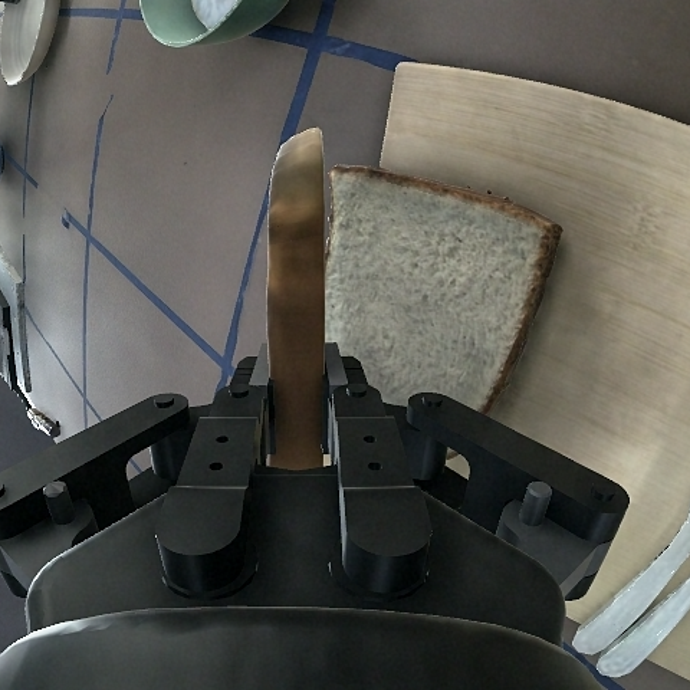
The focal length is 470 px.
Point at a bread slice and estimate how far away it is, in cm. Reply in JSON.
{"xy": [291, 373], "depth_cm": 12.7}
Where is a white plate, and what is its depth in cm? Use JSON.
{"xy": [29, 39], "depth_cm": 47.5}
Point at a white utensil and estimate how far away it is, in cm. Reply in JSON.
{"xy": [643, 638], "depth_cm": 16.0}
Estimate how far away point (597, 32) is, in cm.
13.5
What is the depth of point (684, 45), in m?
0.112
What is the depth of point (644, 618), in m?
0.160
